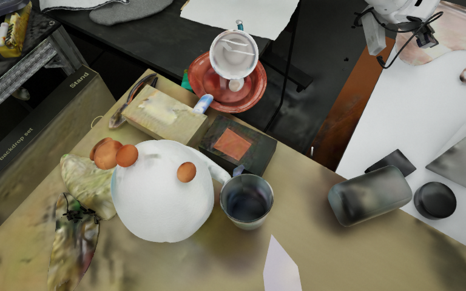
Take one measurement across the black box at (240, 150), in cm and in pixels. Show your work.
Actual span ≈ 13.8 cm
Opposite edges: (205, 133), (268, 164)
Span in the image = √((268 - 205)² + (164 - 133)²) = 70 px
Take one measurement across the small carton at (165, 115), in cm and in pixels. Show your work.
Actual span ≈ 18.1 cm
Opposite edges: (124, 109), (209, 122)
Span in the image = √((209 - 124)² + (122 - 109)²) = 86 px
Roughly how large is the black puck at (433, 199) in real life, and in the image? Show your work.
Actual span ≈ 8.0 cm
Opposite edges: (425, 183), (443, 218)
Span in the image = √((443 - 425)² + (218 - 183)²) = 39 px
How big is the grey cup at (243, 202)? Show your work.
Actual span ≈ 8.5 cm
Opposite edges: (229, 217), (266, 180)
Span in the image = √((266 - 229)² + (217 - 180)²) = 52 px
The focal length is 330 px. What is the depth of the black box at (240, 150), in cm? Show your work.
Distance = focal length · actual span / span in the image = 330 · 13.8 / 70 = 65.1 cm
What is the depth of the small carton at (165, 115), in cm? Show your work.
Distance = focal length · actual span / span in the image = 330 · 18.1 / 86 = 69.5 cm
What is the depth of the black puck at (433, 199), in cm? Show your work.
Distance = focal length · actual span / span in the image = 330 · 8.0 / 39 = 67.7 cm
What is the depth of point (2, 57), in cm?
75.1
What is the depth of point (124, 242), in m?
0.62
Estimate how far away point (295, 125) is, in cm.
157.9
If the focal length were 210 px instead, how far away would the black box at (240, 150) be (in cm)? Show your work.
Distance = focal length · actual span / span in the image = 210 · 13.8 / 70 = 41.4 cm
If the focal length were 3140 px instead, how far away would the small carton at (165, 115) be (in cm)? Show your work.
Distance = focal length · actual span / span in the image = 3140 · 18.1 / 86 = 660.9 cm
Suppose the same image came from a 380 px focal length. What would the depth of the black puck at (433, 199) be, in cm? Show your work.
Distance = focal length · actual span / span in the image = 380 · 8.0 / 39 = 77.9 cm
